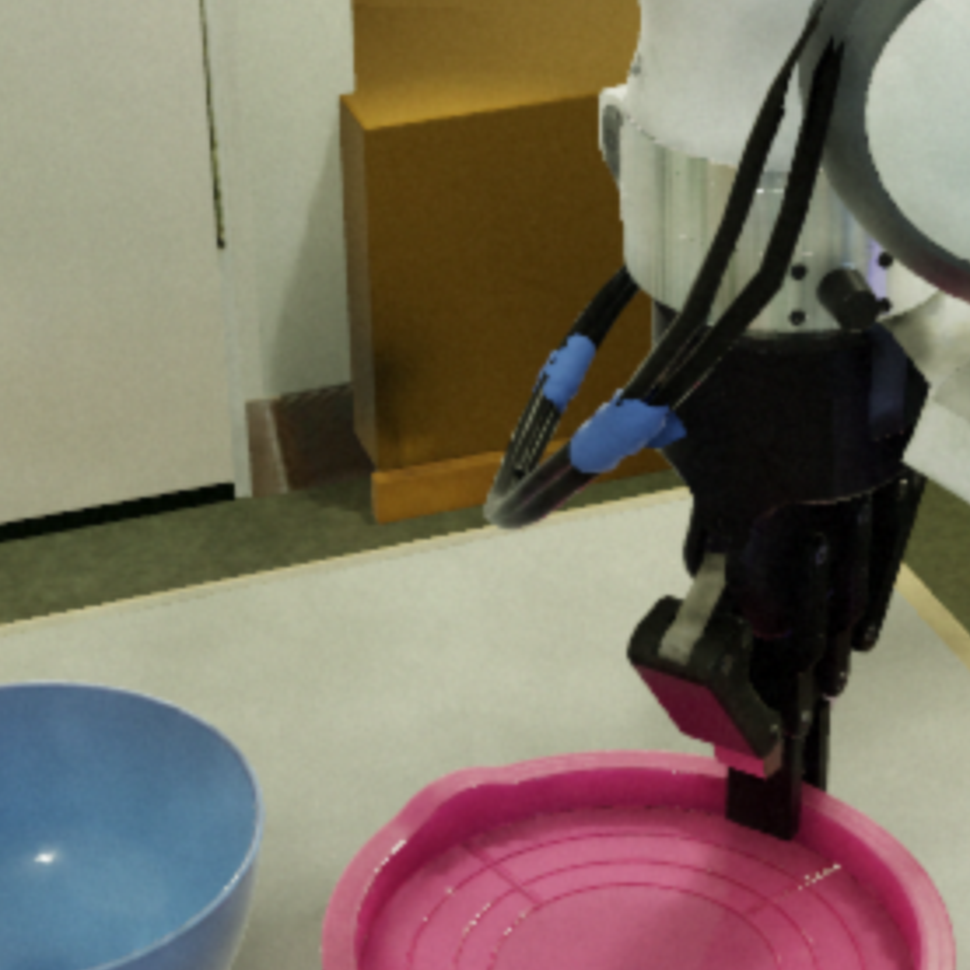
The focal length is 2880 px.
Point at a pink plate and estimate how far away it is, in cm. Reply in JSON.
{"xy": [499, 901], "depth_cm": 83.9}
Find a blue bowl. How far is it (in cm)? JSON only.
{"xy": [33, 947], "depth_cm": 90.0}
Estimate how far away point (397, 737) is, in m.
1.003
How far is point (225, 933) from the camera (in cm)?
82.0
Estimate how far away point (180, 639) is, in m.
1.061
